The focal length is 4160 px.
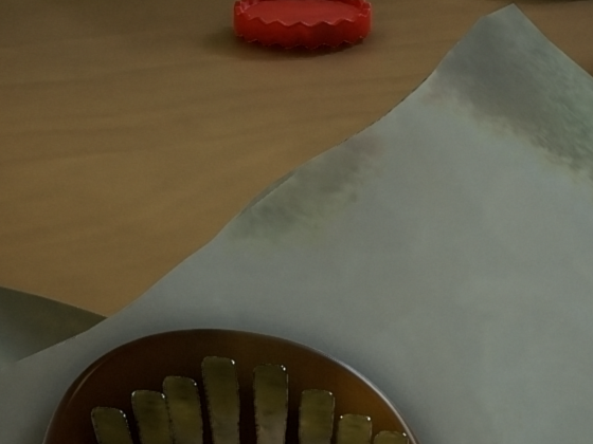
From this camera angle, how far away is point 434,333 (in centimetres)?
56.0

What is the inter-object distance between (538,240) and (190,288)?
2.04 inches

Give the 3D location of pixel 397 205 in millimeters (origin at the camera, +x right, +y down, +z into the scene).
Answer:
(14, -2, 573)

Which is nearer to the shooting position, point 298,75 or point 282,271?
point 282,271

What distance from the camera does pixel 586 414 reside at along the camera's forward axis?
56.2 cm

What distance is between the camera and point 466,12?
0.98 metres

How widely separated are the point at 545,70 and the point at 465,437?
7.6 cm

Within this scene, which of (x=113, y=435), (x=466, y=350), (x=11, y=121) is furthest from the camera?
(x=11, y=121)

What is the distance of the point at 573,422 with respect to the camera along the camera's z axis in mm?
560

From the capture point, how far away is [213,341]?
534mm

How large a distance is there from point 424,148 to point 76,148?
0.29 meters

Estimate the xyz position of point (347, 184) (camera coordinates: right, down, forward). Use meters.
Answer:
(0.007, -0.005, 0.574)

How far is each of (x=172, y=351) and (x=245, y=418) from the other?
1.3cm

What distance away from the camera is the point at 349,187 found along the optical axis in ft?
1.88

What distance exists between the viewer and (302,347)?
1.762ft

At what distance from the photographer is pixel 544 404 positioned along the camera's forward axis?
1.835 ft

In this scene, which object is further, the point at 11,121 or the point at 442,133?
the point at 11,121

